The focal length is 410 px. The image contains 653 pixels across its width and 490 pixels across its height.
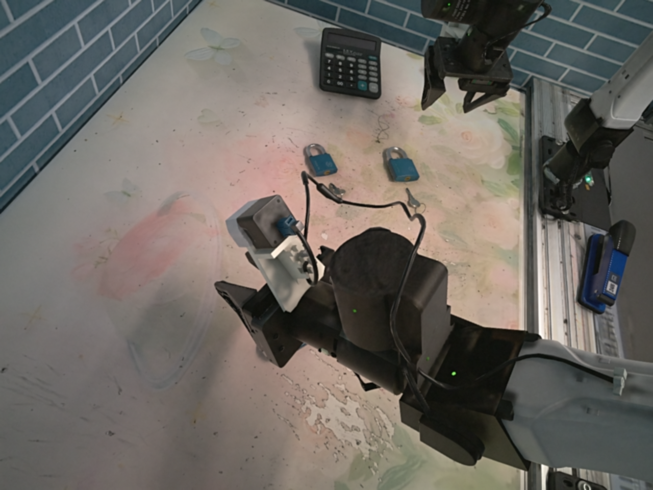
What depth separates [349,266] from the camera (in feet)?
0.87

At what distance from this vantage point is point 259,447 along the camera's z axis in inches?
17.44

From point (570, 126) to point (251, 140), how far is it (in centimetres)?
52.8

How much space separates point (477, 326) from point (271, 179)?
0.42m

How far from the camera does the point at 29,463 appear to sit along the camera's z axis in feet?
1.30

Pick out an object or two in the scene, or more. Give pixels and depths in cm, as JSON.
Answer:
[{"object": "blue padlock", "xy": [407, 169], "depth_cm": 68.4}, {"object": "black calculator", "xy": [354, 67], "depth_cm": 79.2}, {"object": "blue stapler", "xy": [605, 287], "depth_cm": 59.8}]

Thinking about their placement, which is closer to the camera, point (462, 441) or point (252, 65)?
point (462, 441)

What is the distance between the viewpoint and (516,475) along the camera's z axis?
0.48m

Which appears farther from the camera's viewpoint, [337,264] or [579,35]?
[579,35]

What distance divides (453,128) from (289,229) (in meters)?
0.60

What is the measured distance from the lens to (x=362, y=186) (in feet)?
2.19

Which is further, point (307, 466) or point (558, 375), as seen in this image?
point (307, 466)

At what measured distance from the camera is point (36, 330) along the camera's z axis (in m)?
0.46

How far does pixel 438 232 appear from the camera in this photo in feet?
2.13

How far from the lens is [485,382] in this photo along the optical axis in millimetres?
259

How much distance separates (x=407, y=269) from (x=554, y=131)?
0.79 m

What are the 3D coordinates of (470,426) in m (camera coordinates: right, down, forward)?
(0.092, 0.117, 0.264)

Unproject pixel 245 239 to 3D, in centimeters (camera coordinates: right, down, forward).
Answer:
(-6.3, -0.4, 31.8)
